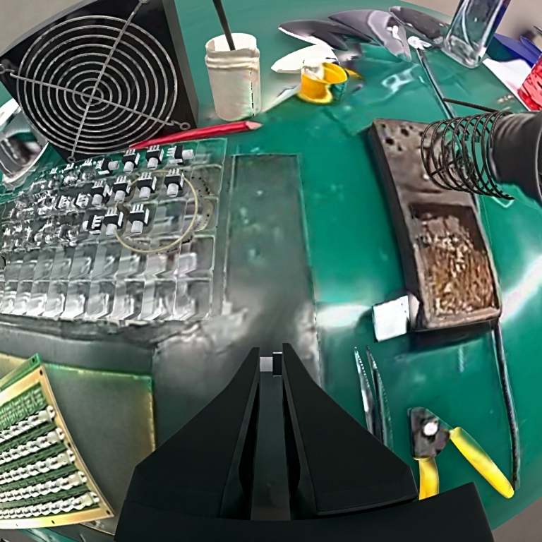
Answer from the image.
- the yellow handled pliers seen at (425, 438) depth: 4.3 inches.
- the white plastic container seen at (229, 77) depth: 5.7 inches.
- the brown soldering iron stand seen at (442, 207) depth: 5.9 inches.
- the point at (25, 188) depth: 6.5 inches.
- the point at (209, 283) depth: 5.5 inches.
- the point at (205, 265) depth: 5.7 inches.
